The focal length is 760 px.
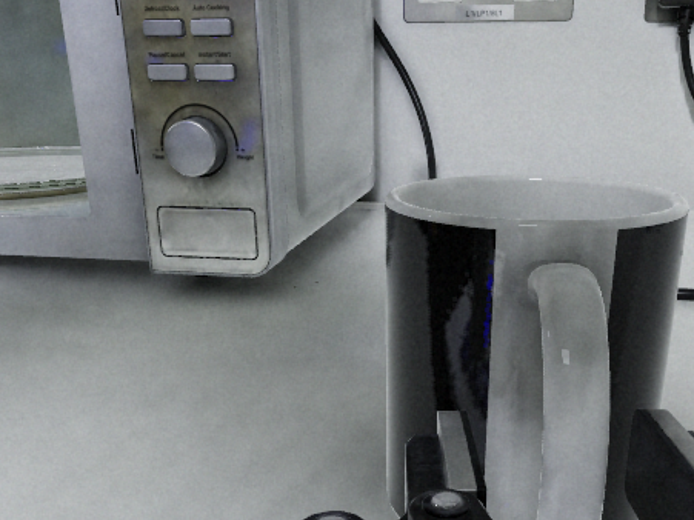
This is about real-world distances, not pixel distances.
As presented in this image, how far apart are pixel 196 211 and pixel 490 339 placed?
298mm

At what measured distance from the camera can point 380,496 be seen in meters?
0.234

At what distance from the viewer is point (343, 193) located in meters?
0.610

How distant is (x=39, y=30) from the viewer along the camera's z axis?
0.772 m

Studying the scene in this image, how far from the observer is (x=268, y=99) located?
432mm

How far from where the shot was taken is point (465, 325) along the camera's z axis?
0.600 feet

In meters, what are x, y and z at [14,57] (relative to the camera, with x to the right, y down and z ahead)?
(-0.318, -0.189, 0.785)

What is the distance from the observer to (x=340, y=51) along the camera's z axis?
0.575 m

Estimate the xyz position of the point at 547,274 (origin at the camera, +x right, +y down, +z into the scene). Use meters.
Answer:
(0.043, 0.004, 0.159)

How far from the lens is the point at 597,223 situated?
171 mm

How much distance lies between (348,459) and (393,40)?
52.2 centimetres

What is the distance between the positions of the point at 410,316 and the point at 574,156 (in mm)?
544

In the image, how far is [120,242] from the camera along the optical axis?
1.637 feet

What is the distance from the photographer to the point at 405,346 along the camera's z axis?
20.0 centimetres

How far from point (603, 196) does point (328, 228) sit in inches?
16.89

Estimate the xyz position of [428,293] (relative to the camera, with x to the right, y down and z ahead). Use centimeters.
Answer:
(2.1, 0.9, 18.9)
